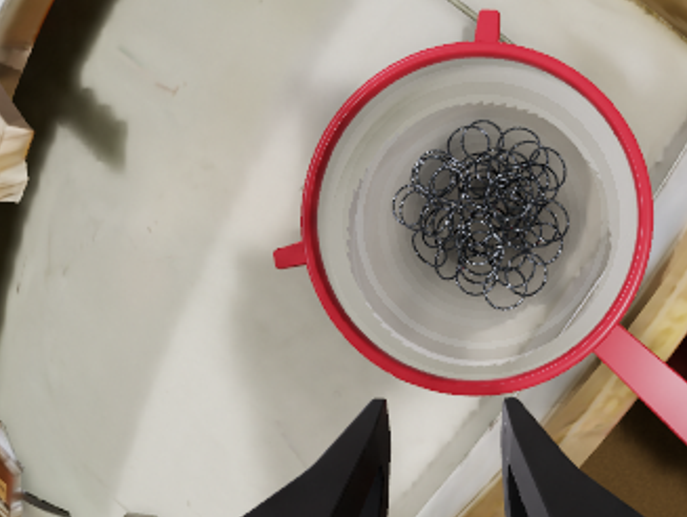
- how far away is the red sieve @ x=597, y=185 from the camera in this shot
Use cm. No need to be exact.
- About 18 cm.
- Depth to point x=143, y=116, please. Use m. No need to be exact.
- About 0.26 m.
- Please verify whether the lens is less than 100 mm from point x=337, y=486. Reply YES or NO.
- YES.
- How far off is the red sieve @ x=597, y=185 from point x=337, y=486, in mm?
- About 168 mm.
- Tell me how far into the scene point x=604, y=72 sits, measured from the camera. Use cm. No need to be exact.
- About 20 cm.
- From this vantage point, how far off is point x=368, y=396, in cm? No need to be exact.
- About 26 cm.
